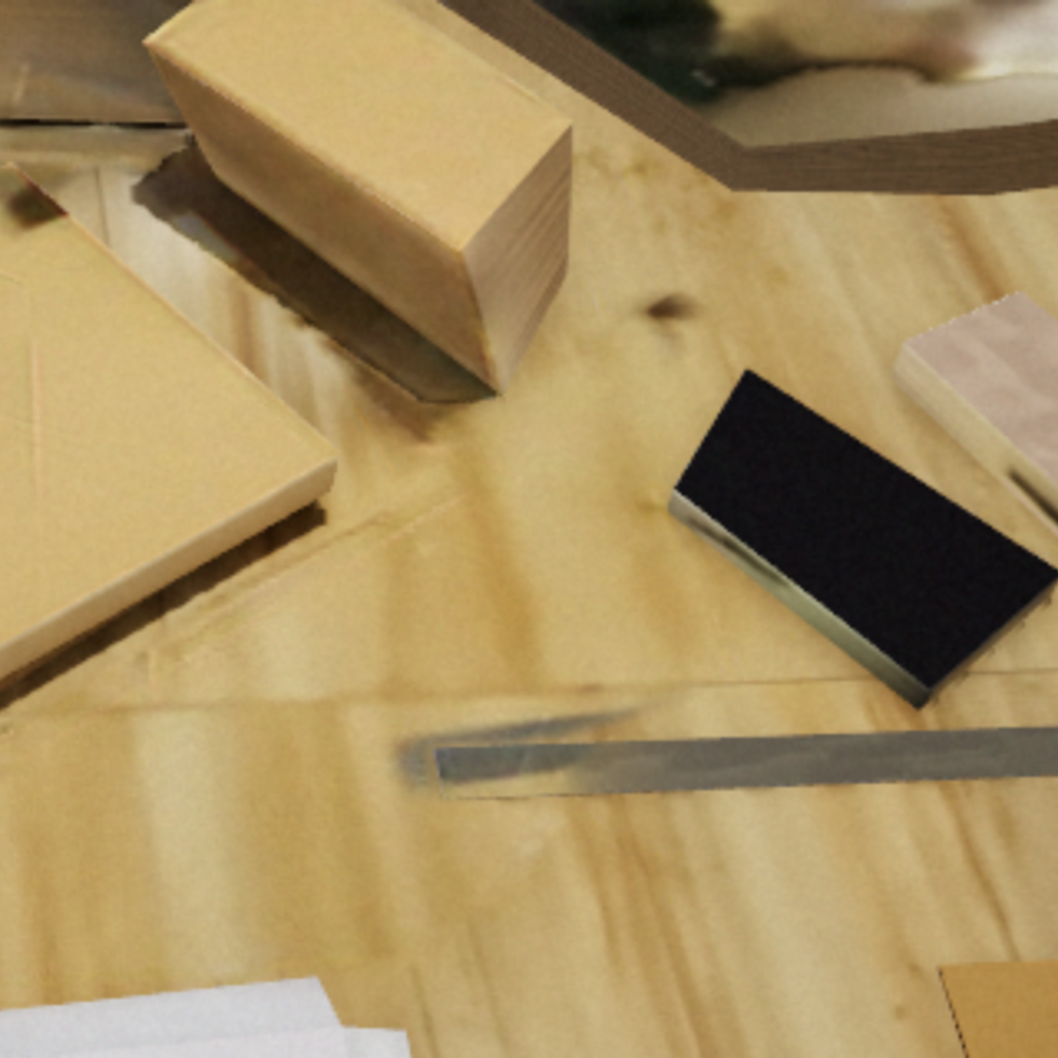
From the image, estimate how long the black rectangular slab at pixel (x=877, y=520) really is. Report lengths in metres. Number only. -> 0.151
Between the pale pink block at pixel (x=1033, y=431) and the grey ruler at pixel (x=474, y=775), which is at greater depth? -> pale pink block
